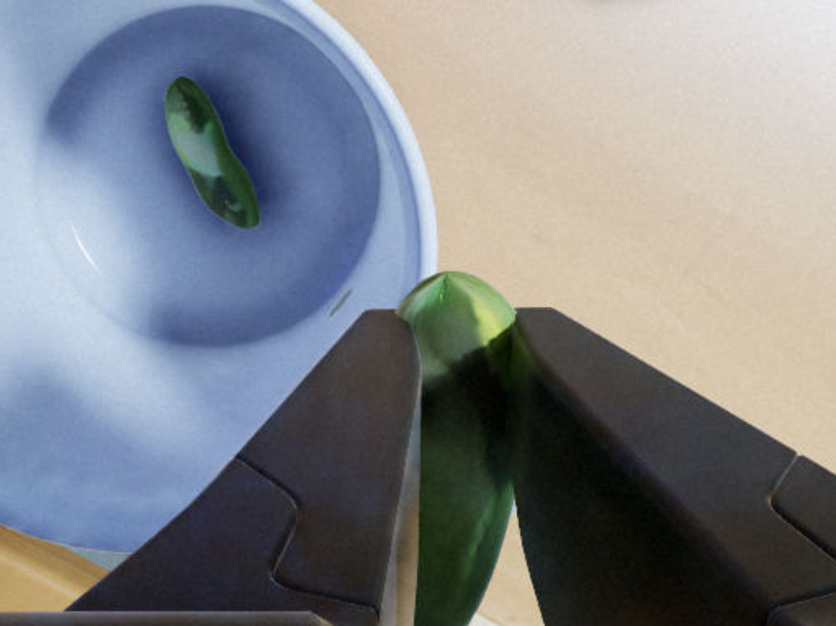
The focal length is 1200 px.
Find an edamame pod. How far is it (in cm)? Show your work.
Location: (187, 136)
Endpoints: (171, 83), (246, 228)
Span in the image = √((246 - 171)² + (228 - 83)²) = 163 px
True span ≈ 3.7 cm
Depth = focal length × true span / span in the image = 1200 × 3.7 / 163 = 27.2 cm
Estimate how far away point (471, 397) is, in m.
0.10
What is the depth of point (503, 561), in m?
0.30
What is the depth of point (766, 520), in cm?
6.5
